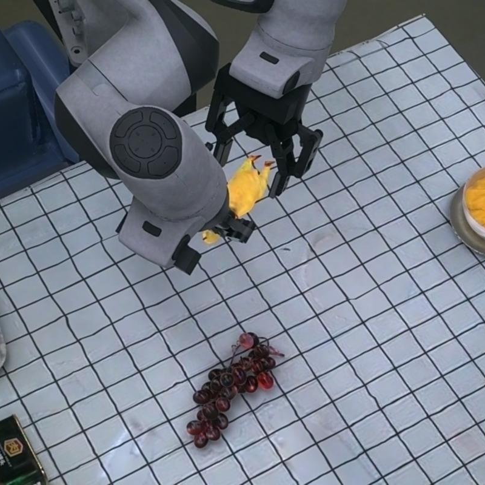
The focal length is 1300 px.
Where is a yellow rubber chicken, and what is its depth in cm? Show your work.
Location: (247, 180)
Edge pixels: (233, 175), (263, 195)
Apparent size = sqrt((263 - 233)^2 + (195 - 175)^2) = 36 px
Actual size ≈ 4.3 cm
Distance = focal length * actual size / apparent size = 1300 * 4.3 / 36 = 155.3 cm
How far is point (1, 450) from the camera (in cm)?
147.7
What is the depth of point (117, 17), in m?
1.763
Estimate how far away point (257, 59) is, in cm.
141.4
